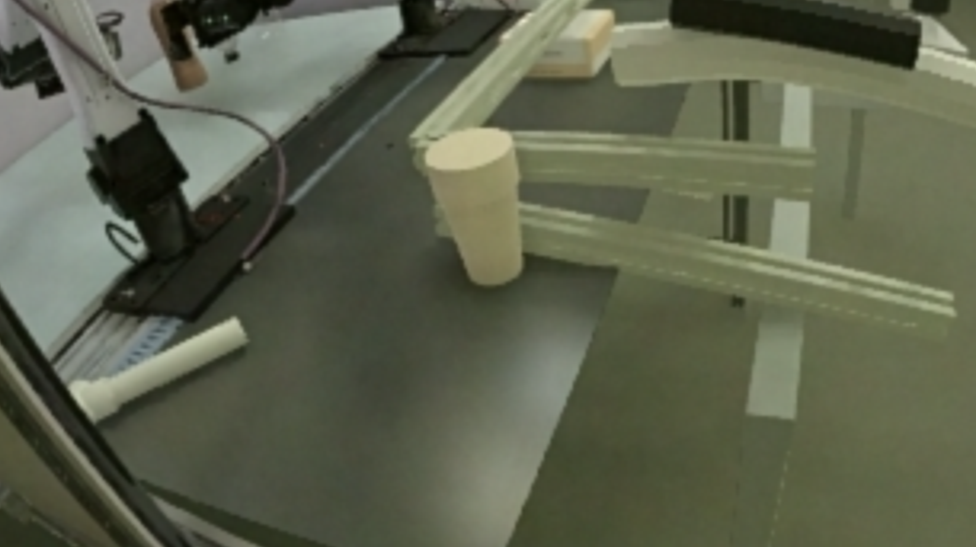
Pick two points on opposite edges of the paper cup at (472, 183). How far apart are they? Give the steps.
Real size ≈ 12.6 cm
Edge pixels: (470, 128), (477, 284)
Size in the image = √((477 − 470)² + (284 − 128)²) = 156 px
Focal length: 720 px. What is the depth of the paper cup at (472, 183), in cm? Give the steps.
Depth = focal length × real size / size in the image = 720 × 12.6 / 156 = 58.2 cm
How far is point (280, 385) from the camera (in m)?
0.54
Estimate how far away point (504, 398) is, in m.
0.49
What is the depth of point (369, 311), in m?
0.59
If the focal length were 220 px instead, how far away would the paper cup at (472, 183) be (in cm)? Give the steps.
Depth = focal length × real size / size in the image = 220 × 12.6 / 156 = 17.8 cm
